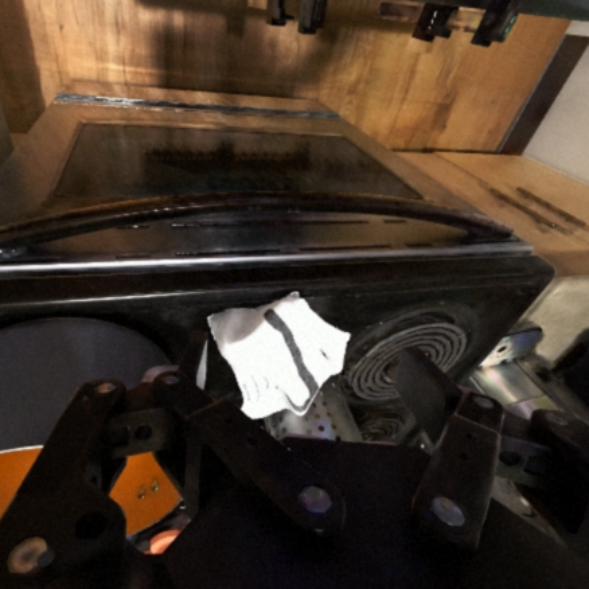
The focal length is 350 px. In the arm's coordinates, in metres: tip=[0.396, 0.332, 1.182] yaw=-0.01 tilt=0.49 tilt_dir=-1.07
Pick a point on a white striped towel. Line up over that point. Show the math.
White striped towel: pixel (273, 367)
Spot straight below the gripper: (169, 45)
Offset right in the image: about 0.034 m
Offset up in the image: about -0.151 m
Image right, in the arm's axes = (cos(yaw), sin(yaw)) = (cos(-0.01), sin(-0.01)) = (1.000, -0.010)
Image up, in the arm's axes = (-sin(yaw), cos(yaw)) = (0.010, 1.000)
Move = offset right * image right + offset up * image up = 0.034 * (1.000, -0.010) + (-0.151) * (0.010, 1.000) = (0.032, -0.151) m
New position = tip + move = (0.396, 0.332) + (0.032, -0.151) = (0.428, 0.181) m
Distance to move = sqrt(0.032^2 + (-0.151)^2) = 0.154 m
Lined up before moving (within 0.02 m)? 0.154 >= 0.02, so no
